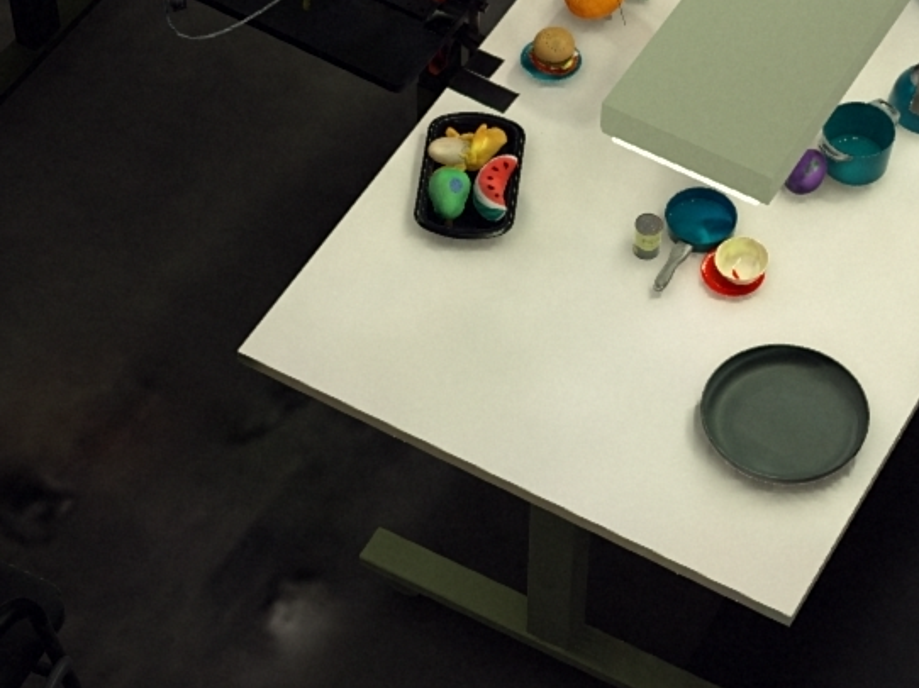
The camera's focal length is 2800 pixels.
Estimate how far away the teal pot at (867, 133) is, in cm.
446.7
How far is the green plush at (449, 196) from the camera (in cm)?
432.3
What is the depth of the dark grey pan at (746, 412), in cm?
405.9
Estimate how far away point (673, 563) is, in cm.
392.3
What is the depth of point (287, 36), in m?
4.507
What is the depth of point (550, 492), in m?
3.988
